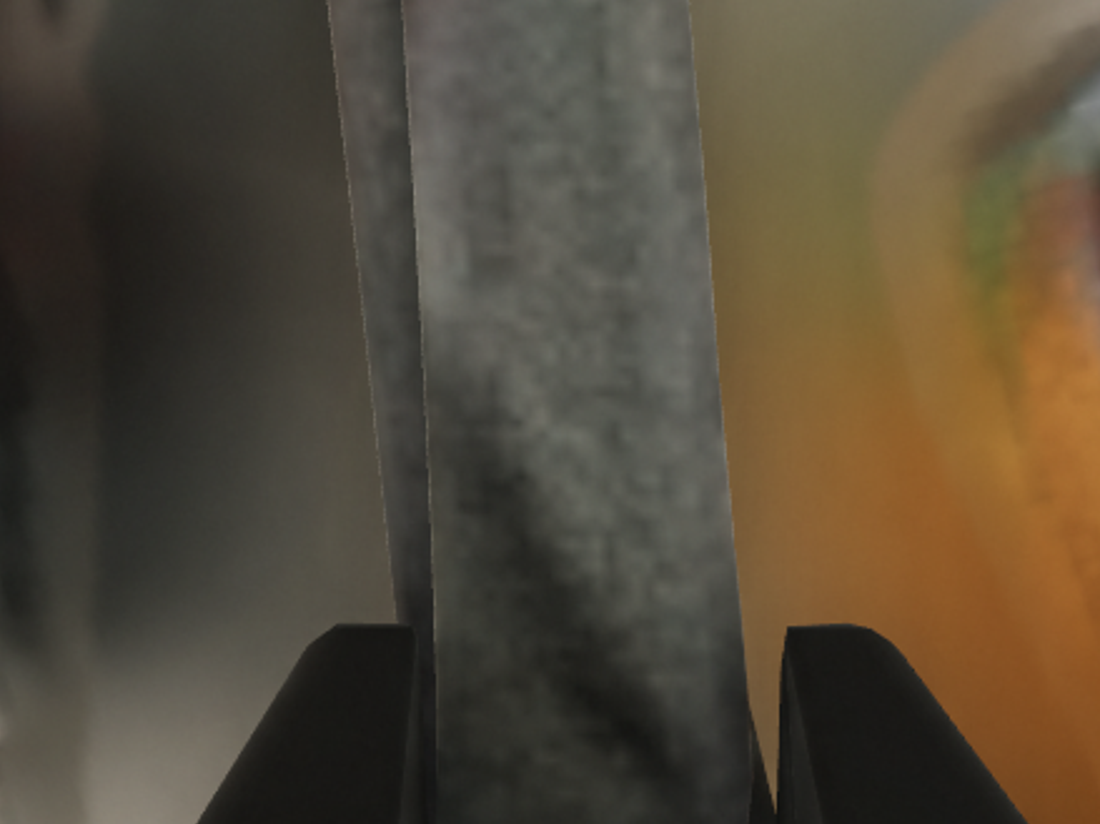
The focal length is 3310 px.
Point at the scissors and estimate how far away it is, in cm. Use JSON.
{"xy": [557, 349], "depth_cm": 10.4}
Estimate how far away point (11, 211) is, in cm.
14.9
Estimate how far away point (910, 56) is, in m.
0.148
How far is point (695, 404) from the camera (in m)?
0.104
